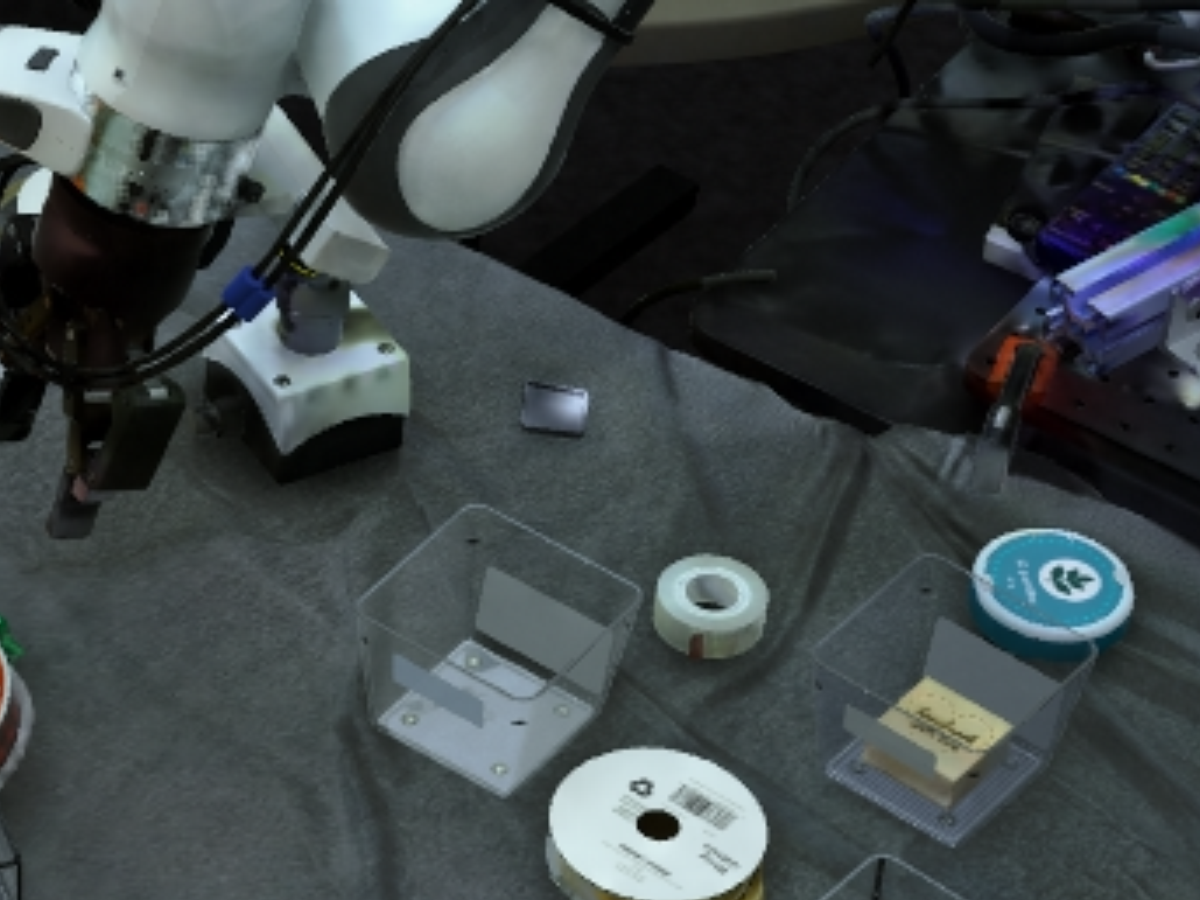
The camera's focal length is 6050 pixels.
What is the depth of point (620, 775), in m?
2.769
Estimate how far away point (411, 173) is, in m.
2.541
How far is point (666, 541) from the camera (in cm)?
292.2
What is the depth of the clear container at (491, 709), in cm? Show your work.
Physical size ≈ 12.3 cm
Edge pixels: (377, 585), (601, 709)
Size in the image = √((601 - 377)² + (709 - 585)²) = 256 px
Distance from the camera = focal length · physical size / size in the image = 6050 · 12.3 / 256 = 290.7 cm
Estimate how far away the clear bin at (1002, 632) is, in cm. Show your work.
Physical size ≈ 12.3 cm
Edge pixels: (827, 634), (1049, 760)
Size in the image = √((1049 - 827)² + (760 - 634)²) = 255 px
Distance from the camera = focal length · physical size / size in the image = 6050 · 12.3 / 255 = 291.8 cm
